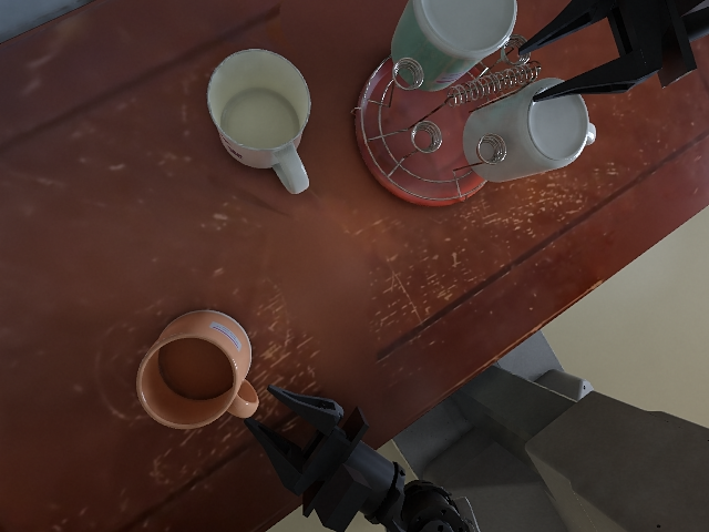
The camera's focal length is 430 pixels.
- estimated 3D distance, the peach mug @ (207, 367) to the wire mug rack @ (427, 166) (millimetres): 336
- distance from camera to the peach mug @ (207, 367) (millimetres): 461
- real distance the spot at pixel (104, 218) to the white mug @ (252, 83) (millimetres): 207
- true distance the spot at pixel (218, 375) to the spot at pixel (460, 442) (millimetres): 846
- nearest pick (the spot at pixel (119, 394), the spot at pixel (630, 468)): spot at pixel (119, 394)
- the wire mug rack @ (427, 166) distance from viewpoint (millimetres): 513
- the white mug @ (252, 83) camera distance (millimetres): 449
